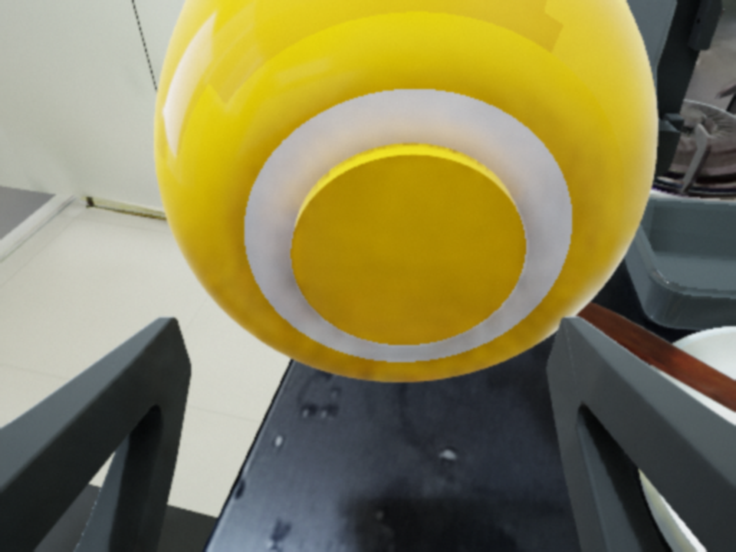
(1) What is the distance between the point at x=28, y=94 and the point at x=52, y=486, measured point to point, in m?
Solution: about 1.981 metres
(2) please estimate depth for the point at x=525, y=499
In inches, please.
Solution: about 11.6 inches
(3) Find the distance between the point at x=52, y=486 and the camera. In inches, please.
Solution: about 2.3 inches
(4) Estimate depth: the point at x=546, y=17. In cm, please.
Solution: about 9.3 centimetres
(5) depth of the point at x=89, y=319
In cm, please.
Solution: about 146.1 centimetres
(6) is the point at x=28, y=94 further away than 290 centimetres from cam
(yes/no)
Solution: no
